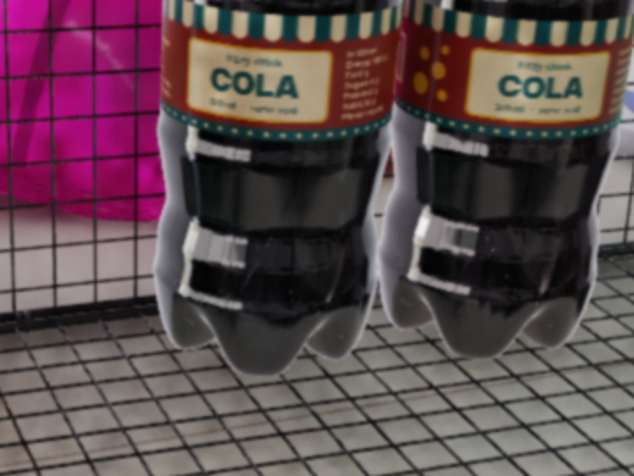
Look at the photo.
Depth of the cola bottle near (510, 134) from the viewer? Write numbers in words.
Three hundred sixty-four millimetres
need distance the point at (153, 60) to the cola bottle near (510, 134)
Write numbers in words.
One hundred seventy-three millimetres
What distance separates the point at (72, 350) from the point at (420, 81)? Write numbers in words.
One hundred nineteen millimetres
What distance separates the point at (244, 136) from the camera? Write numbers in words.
Three hundred forty-four millimetres
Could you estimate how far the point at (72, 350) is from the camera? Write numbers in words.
Three hundred seventy-nine millimetres
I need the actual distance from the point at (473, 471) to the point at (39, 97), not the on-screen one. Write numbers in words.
Two hundred twenty-eight millimetres
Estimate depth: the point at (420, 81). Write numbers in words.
Three hundred seventy-three millimetres
